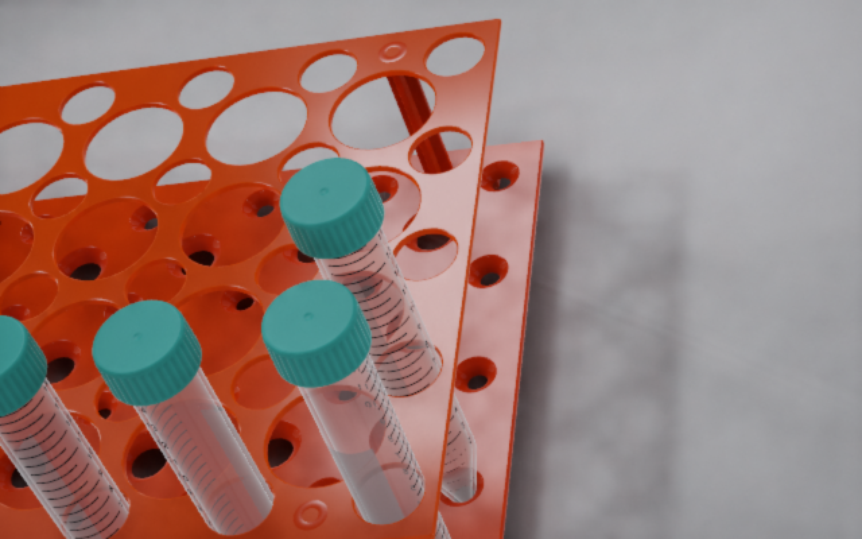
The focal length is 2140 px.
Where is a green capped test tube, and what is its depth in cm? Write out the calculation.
Position in the image: (232, 511)
Opposite edges: (177, 476), (241, 439)
Apparent size = √((241 − 177)² + (476 − 439)²) = 74 px
Real size ≈ 1.6 cm
Depth = focal length × real size / apparent size = 2140 × 1.6 / 74 = 46.3 cm
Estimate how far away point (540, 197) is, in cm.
61.8
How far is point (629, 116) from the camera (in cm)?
63.1
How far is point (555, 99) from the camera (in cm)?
64.4
